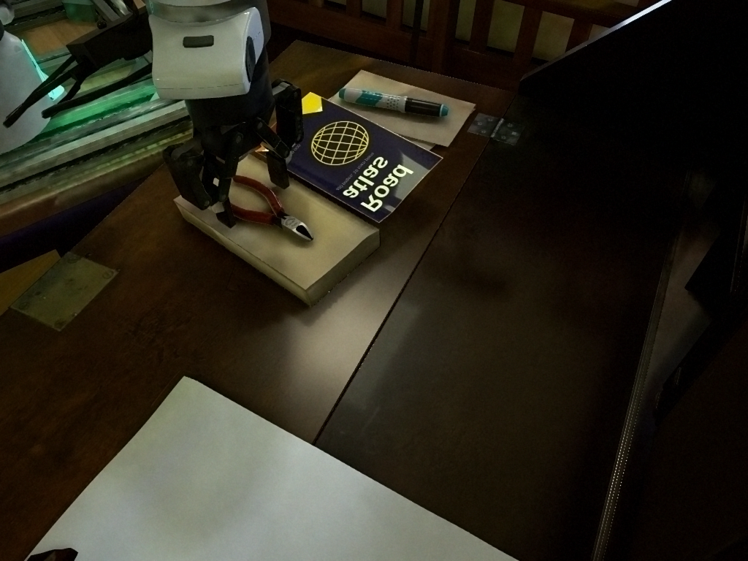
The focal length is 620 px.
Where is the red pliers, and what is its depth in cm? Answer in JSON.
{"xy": [291, 223], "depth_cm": 59.5}
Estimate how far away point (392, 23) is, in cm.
139.3
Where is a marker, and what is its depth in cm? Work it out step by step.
Location: (383, 103)
Endpoints: (339, 94), (405, 104)
Apparent size = √((405 − 339)² + (104 − 94)²) = 67 px
Physical size ≈ 8.6 cm
Depth = focal length × physical size / apparent size = 620 × 8.6 / 67 = 79.6 cm
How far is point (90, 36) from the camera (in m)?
0.487
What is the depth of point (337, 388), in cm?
52.5
